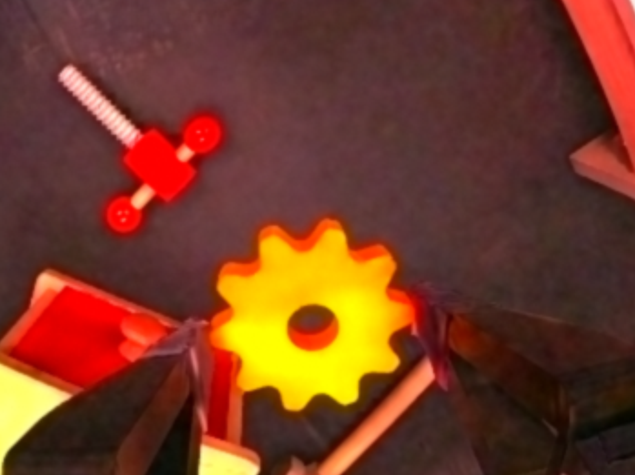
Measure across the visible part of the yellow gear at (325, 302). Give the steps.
True span ≈ 5.2 cm
Opposite edges: (234, 372), (389, 253)
Span in the image = √((389 − 234)² + (372 − 253)²) = 195 px
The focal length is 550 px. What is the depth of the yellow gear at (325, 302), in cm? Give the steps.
Depth = focal length × true span ÷ span in the image = 550 × 5.2 ÷ 195 = 14.7 cm
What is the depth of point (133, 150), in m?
0.276
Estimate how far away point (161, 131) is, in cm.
29.9
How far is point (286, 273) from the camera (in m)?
0.136
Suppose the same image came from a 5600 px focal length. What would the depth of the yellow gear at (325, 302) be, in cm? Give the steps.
Depth = focal length × true span ÷ span in the image = 5600 × 5.2 ÷ 195 = 149.3 cm
